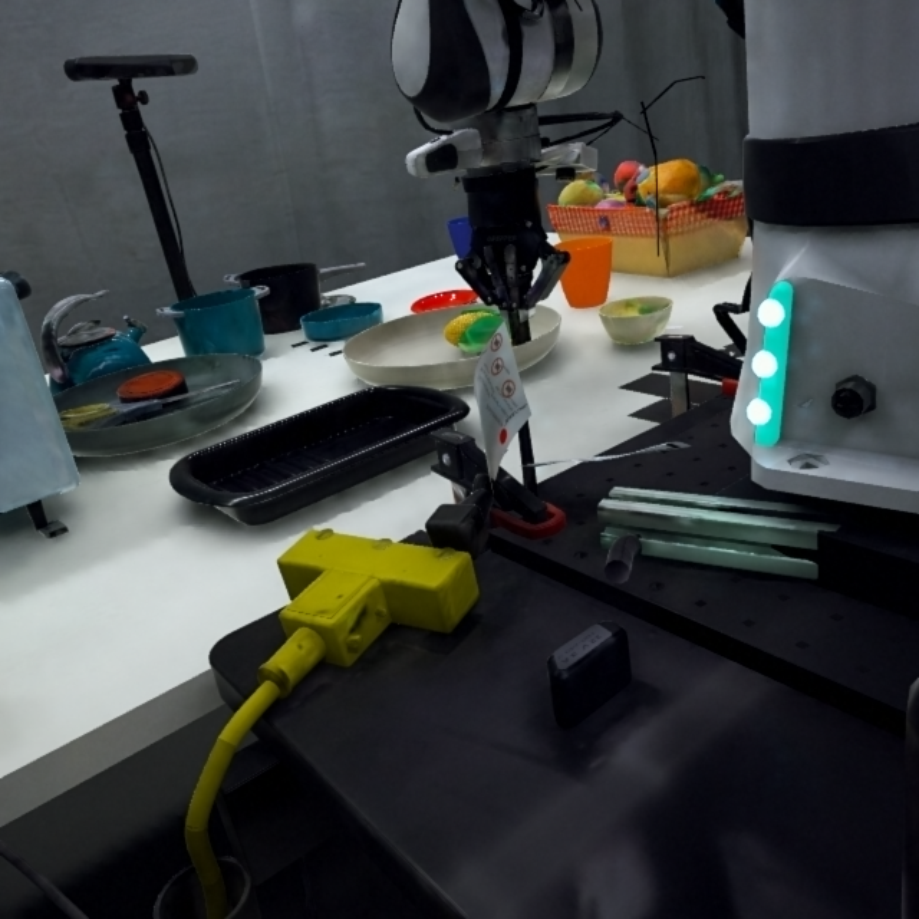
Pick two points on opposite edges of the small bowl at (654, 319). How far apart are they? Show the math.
Physical size ≈ 7.2 cm
Edge pixels: (602, 324), (670, 316)
Size in pixels = √((670 - 602)² + (324 - 316)²) = 68 px
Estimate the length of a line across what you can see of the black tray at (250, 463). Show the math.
Physical size ≈ 24.2 cm
Edge pixels: (194, 501), (463, 401)
Size in pixels = √((463 - 194)² + (501 - 401)²) = 287 px
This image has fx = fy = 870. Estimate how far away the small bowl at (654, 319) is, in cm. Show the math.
Depth = focal length × physical size / size in pixels = 870 × 7.2 / 68 = 92.1 cm
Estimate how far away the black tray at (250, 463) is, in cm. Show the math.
Depth = focal length × physical size / size in pixels = 870 × 24.2 / 287 = 73.4 cm
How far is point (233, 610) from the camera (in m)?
0.55
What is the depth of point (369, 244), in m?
1.89
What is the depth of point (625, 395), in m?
0.81
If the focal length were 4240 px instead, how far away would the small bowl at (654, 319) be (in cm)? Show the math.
Depth = focal length × physical size / size in pixels = 4240 × 7.2 / 68 = 448.9 cm
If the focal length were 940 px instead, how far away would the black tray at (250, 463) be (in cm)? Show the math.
Depth = focal length × physical size / size in pixels = 940 × 24.2 / 287 = 79.3 cm
